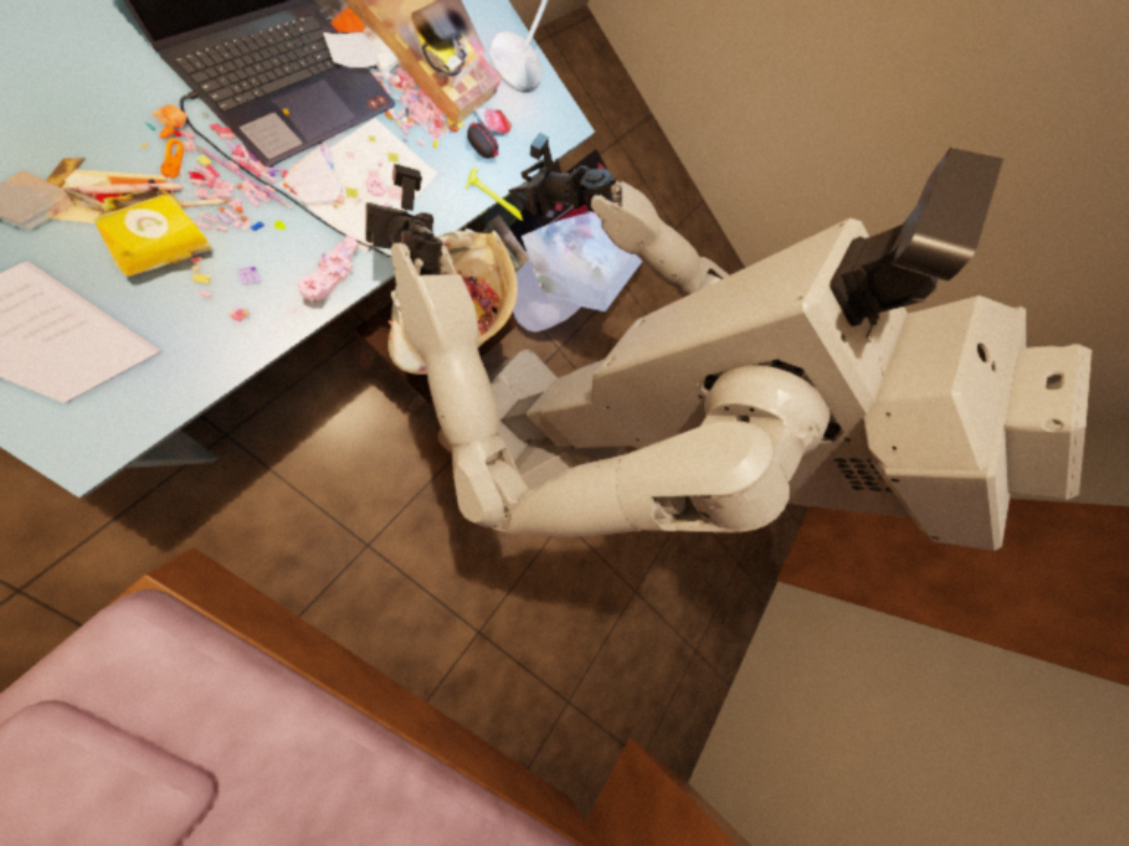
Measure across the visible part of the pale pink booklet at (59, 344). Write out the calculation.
Actual size ~ 15.7 cm
Endpoints: (29, 388), (88, 302)
Apparent size = sqrt((88 - 29)**2 + (388 - 302)**2) = 104 px
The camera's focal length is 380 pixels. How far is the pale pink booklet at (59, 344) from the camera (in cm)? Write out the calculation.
Distance = focal length * actual size / apparent size = 380 * 15.7 / 104 = 57.4 cm
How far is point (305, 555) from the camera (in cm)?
135.1
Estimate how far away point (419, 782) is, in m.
1.051
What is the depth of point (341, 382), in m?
1.445
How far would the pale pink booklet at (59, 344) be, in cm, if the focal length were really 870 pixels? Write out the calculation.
Distance = focal length * actual size / apparent size = 870 * 15.7 / 104 = 131.3 cm
